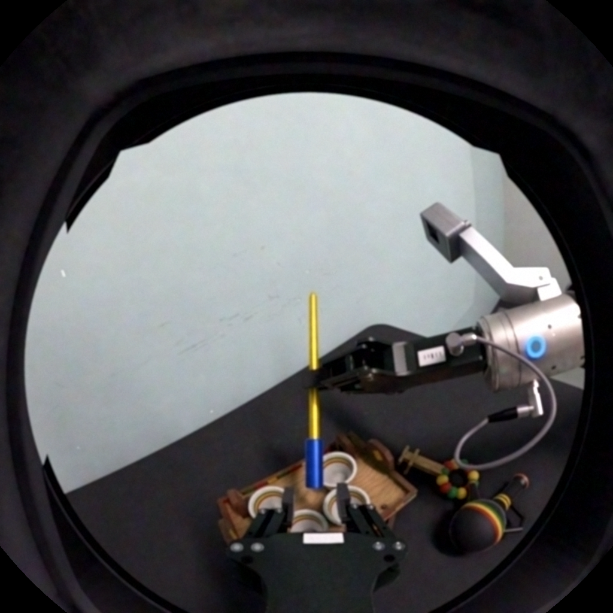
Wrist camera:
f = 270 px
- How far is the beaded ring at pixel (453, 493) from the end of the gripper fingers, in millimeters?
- 227 mm
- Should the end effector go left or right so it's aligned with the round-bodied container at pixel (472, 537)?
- Right
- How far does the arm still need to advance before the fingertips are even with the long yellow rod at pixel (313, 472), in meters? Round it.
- 0.02 m
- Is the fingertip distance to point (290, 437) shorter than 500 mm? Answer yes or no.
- Yes
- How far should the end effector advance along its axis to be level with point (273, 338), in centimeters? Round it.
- 39 cm
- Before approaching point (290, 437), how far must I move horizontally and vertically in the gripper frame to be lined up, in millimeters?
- Left by 38 mm; down by 83 mm
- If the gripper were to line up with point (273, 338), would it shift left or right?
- Left
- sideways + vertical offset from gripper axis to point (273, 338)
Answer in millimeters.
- Left by 80 mm; up by 79 mm
